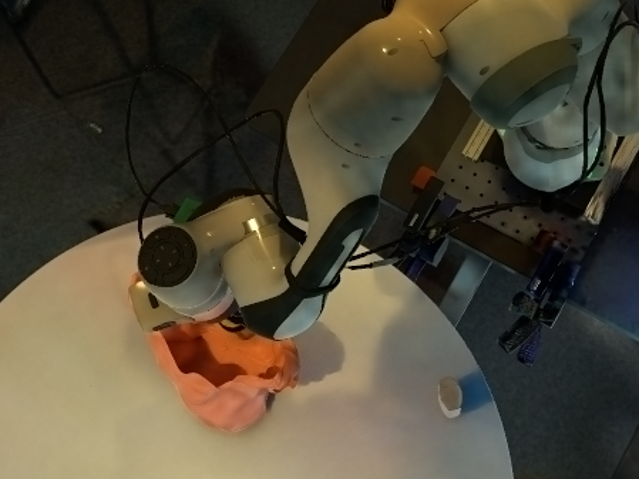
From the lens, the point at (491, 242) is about 5 ft away.
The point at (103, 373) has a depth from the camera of 5 ft.
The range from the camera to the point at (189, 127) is 9 ft.
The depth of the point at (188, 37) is 9 ft.
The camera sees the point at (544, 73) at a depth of 3 ft.
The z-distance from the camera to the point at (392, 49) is 3 ft.
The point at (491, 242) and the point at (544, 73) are 2 ft apart.
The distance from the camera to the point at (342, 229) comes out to 3 ft.
